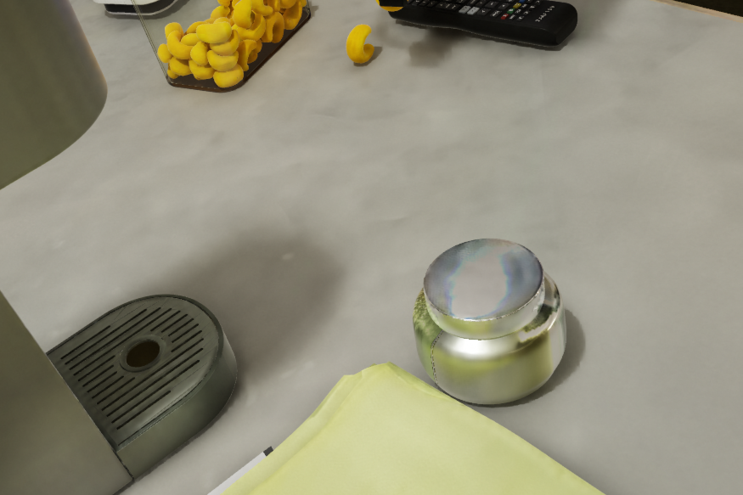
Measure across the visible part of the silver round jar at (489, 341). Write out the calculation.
Actual span: about 7.9 cm
Opposite edges: (416, 352), (566, 331)
Apparent span = sqrt((566 - 416)^2 + (352 - 331)^2) = 151 px
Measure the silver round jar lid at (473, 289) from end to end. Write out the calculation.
Actual span: about 6.0 cm
Opposite edges: (425, 298), (544, 278)
Apparent span = sqrt((544 - 425)^2 + (298 - 278)^2) = 121 px
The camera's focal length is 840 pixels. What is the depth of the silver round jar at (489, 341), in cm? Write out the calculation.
Distance = focal length * actual span / apparent span = 840 * 7.9 / 151 = 43.9 cm
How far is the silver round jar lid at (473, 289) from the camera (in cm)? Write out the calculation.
Distance = focal length * actual span / apparent span = 840 * 6.0 / 121 = 41.7 cm
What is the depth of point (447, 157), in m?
0.61
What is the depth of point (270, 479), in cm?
42.3
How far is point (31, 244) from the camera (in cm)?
66.8
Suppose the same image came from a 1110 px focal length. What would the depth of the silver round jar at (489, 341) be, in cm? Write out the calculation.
Distance = focal length * actual span / apparent span = 1110 * 7.9 / 151 = 58.1 cm
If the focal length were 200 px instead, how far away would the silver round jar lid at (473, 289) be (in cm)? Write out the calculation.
Distance = focal length * actual span / apparent span = 200 * 6.0 / 121 = 9.9 cm
